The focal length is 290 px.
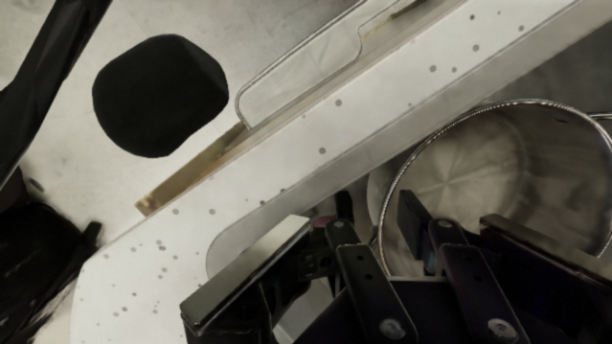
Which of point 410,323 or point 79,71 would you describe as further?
point 79,71

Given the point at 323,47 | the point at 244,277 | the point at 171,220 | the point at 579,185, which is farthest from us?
the point at 323,47

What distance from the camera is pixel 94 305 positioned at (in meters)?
0.161

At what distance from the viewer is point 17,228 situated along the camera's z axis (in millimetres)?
666

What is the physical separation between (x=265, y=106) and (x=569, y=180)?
219mm

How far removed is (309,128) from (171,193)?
0.309ft

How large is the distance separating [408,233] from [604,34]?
138mm

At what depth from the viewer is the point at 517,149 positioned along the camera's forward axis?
0.664 feet

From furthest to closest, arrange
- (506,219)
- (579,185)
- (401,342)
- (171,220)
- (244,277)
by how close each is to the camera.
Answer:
1. (579,185)
2. (171,220)
3. (506,219)
4. (244,277)
5. (401,342)

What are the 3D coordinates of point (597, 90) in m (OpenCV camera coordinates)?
(0.164, -0.046, 0.165)

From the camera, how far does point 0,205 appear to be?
600 millimetres

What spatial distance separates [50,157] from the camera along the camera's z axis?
71.5 cm

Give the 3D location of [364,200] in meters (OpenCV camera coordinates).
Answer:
(0.043, 0.021, 0.216)

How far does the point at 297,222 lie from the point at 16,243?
2.814ft

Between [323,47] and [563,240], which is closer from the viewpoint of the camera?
[563,240]

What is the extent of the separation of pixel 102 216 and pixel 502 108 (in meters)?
0.892

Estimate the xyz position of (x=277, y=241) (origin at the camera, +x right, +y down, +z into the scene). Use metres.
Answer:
(-0.010, 0.025, 0.106)

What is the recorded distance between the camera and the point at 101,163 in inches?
28.42

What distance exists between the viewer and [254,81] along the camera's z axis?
9.96 inches

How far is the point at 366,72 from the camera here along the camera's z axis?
125mm

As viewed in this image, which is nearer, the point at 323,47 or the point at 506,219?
the point at 506,219

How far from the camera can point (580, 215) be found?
0.173 m

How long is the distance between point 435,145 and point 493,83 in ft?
0.265
